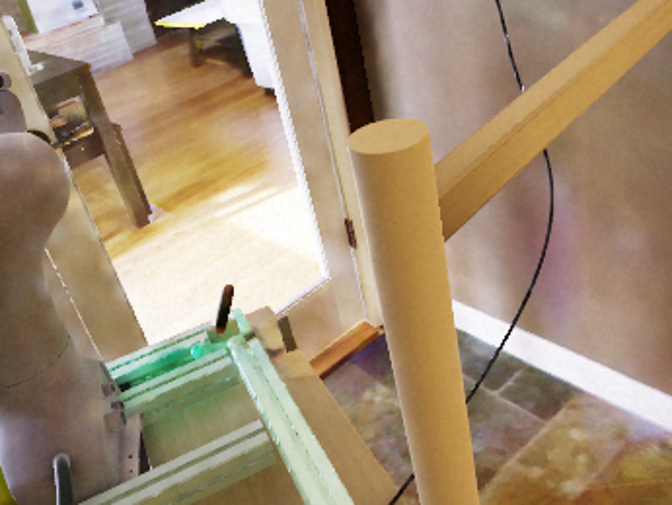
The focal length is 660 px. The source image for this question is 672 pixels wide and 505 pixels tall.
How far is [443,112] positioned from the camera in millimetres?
1597

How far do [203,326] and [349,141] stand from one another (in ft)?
2.281

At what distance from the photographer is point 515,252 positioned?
165.6 centimetres

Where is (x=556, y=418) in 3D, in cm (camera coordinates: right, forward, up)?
(53.9, 165.3, -40.6)

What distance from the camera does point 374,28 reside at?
1.625 metres

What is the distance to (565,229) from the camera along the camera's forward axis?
149.7 cm

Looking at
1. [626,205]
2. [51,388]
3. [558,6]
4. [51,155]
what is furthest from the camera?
[626,205]

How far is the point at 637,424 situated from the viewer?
1.595 m

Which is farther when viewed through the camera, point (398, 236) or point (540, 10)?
point (540, 10)

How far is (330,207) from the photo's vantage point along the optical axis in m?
1.802

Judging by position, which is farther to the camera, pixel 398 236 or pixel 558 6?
pixel 558 6

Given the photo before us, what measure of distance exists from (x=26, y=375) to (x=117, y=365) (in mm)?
194

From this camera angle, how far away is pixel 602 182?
53.62 inches

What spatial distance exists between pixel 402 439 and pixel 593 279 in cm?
60.8

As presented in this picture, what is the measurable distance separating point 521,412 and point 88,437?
4.059 ft

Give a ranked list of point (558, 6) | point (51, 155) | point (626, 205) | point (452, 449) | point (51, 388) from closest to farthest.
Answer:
1. point (452, 449)
2. point (51, 155)
3. point (51, 388)
4. point (558, 6)
5. point (626, 205)

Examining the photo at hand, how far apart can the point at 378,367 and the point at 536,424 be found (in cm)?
46.6

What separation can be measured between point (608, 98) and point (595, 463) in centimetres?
81.7

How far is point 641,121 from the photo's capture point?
4.045 feet

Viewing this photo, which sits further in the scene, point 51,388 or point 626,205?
point 626,205

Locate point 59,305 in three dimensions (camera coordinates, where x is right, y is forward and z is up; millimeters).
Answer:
(-579, 1361, -109)

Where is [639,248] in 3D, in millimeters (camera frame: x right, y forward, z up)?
(622, 1377, 9)

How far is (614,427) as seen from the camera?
1598mm
